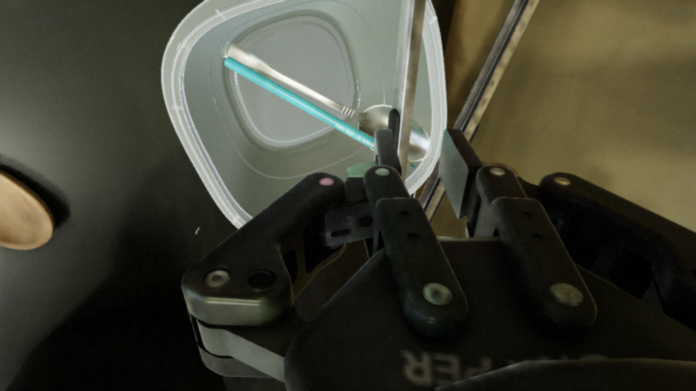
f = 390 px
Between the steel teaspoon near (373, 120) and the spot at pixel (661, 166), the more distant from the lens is the steel teaspoon near (373, 120).
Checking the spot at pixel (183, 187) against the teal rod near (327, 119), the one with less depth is the teal rod near (327, 119).
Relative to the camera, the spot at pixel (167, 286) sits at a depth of 353 mm.
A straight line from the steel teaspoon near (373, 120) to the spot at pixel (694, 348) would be 229 mm long.
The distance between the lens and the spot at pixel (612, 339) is 75 mm.
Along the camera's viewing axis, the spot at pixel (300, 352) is 73 mm out.
